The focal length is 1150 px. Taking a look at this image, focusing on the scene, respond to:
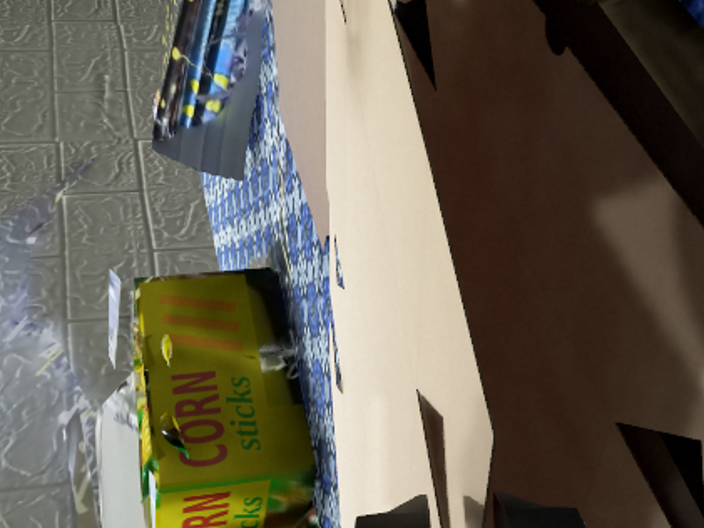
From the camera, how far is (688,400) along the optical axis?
272 mm

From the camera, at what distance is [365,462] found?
0.459 m

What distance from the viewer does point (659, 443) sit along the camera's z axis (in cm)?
29.3

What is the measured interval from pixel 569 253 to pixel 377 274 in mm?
67

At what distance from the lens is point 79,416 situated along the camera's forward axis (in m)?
1.047

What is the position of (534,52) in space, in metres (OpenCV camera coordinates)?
(0.055, -0.064, 0.346)

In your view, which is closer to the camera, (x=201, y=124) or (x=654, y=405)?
(x=654, y=405)

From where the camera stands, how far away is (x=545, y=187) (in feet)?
1.131

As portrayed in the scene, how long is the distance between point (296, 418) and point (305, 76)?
246 millimetres

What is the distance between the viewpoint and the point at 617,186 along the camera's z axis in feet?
0.981

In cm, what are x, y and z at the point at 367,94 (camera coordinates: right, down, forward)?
(0.5, -5.4, 36.3)

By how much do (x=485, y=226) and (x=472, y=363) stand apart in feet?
0.641

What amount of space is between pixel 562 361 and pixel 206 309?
1.856 feet

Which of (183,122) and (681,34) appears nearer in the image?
(681,34)

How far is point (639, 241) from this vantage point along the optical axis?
0.290 meters

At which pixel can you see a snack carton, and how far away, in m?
(209, 493), 0.800 m

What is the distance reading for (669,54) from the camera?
0.939 feet

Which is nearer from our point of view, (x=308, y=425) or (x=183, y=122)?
(x=308, y=425)
